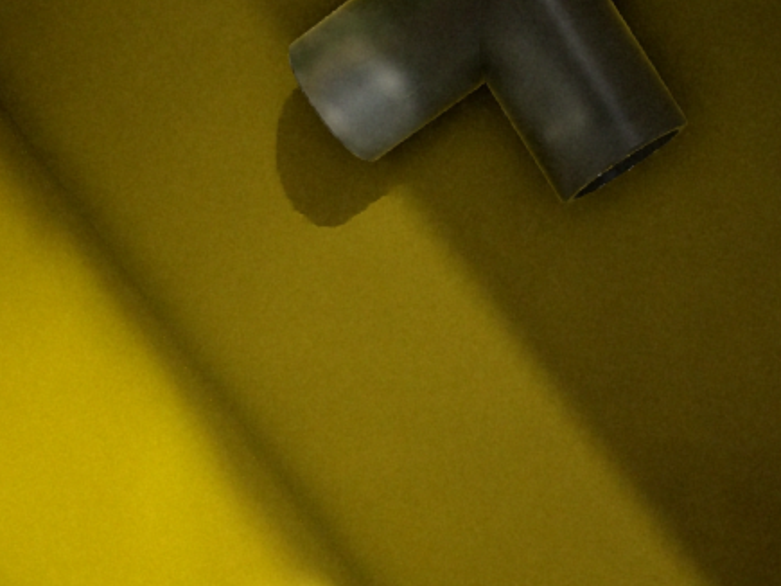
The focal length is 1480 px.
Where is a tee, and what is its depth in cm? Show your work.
Pixel: (579, 78)
Opposite edges: (305, 97), (672, 97)
Apparent size = 672 - 305 = 367 px
Real size ≈ 5.2 cm
Distance = focal length × real size / apparent size = 1480 × 5.2 / 367 = 21.0 cm
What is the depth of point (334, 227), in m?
0.237
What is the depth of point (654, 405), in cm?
22.7
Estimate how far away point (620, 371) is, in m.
0.227
